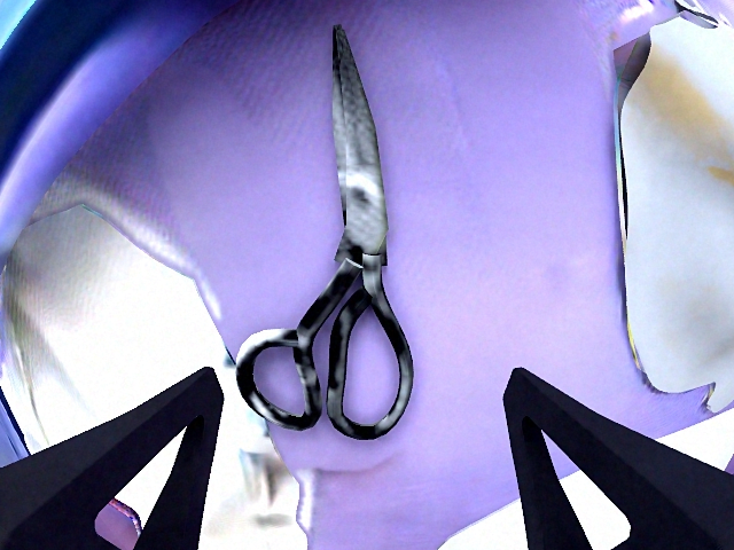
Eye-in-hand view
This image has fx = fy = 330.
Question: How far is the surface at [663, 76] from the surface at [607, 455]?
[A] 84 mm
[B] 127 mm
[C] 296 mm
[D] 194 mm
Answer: D

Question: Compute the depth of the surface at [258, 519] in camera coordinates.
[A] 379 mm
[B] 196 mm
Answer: B

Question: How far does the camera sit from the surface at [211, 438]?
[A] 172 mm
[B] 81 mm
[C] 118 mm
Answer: B

